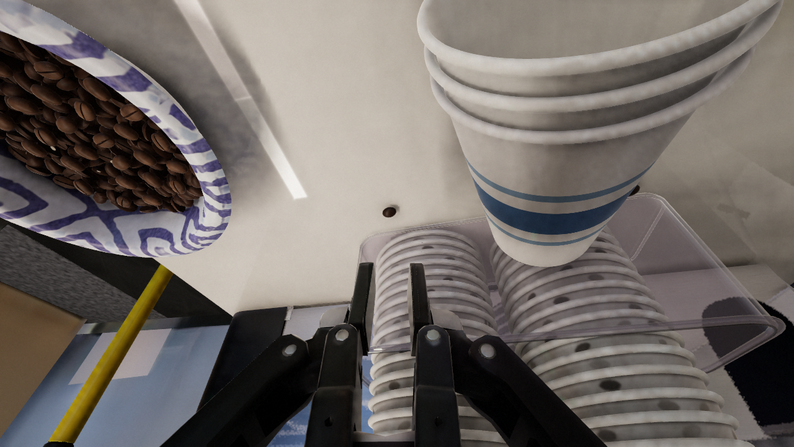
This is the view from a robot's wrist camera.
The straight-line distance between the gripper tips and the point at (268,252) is 15.2 centimetres.
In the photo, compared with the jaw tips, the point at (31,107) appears higher.
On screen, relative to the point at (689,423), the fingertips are higher.
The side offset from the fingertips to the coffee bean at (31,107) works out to 17.0 centimetres to the left.
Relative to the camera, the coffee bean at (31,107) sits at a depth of 14.2 centimetres.
